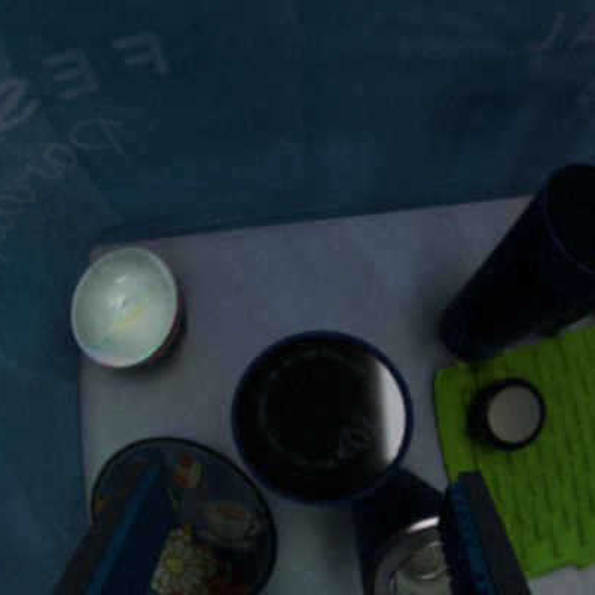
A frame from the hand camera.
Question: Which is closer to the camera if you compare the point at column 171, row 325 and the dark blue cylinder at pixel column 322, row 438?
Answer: dark blue cylinder at pixel column 322, row 438

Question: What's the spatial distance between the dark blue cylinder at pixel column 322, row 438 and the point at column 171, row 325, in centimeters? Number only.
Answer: 22

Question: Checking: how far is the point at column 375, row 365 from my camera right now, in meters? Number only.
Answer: 0.14

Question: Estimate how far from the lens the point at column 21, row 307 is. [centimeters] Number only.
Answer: 28

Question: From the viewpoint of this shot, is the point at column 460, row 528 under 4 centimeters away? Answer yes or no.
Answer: no

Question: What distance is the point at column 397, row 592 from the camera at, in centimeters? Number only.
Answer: 14

